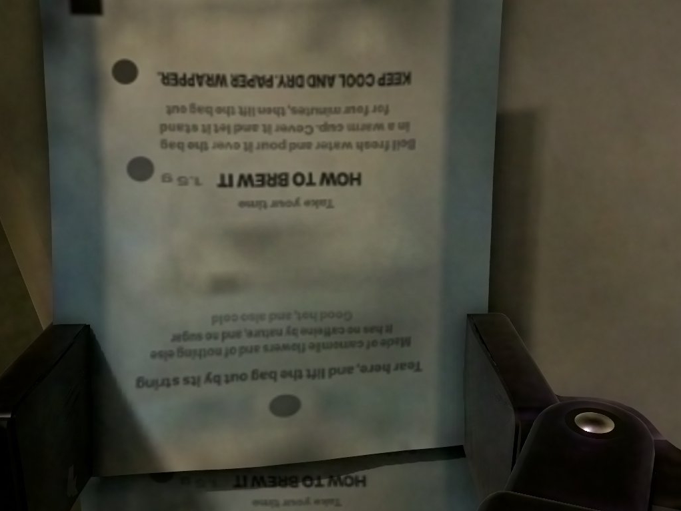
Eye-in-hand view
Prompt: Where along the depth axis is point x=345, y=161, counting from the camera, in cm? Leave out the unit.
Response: 11.4

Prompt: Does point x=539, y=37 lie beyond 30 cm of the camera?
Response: no

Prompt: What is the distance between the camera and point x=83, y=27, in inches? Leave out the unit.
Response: 4.3

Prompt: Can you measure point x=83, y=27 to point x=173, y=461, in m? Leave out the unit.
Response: 0.065

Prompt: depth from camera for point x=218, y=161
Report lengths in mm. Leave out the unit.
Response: 112

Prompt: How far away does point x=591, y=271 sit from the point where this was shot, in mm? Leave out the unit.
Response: 144

